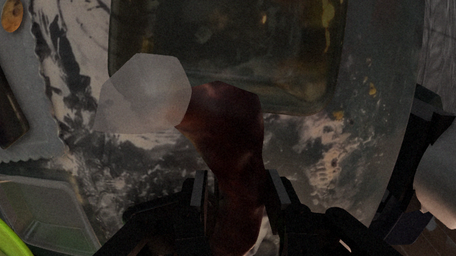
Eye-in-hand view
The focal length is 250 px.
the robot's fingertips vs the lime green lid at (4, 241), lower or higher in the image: Higher.
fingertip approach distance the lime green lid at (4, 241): 7 cm.
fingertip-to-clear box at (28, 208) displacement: 32 cm to the left, 16 cm down and 12 cm forward.
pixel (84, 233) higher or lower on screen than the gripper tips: Lower.
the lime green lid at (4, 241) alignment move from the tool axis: 38 cm to the left and 21 cm down.
